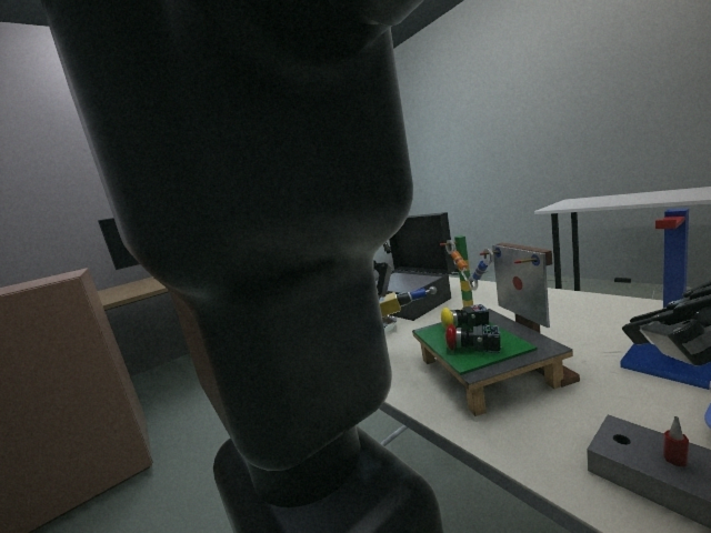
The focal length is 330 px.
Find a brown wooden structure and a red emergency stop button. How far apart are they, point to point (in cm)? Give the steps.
Brown wooden structure: at (562, 376), depth: about 49.5 cm
Red emergency stop button: at (481, 340), depth: about 49.3 cm
Offset across the image: about 13.6 cm
Depth offset = 49.5 - 49.3 = 0.2 cm
Distance = sqrt(offset across the image^2 + depth offset^2) = sqrt(13.6^2 + 0.2^2) = 13.6 cm
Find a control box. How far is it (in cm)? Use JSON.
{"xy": [613, 445], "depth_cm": 35.1}
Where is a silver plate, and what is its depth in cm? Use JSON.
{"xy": [517, 293], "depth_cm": 56.2}
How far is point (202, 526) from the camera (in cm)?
119.1
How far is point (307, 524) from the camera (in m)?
0.296
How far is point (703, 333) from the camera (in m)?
0.240
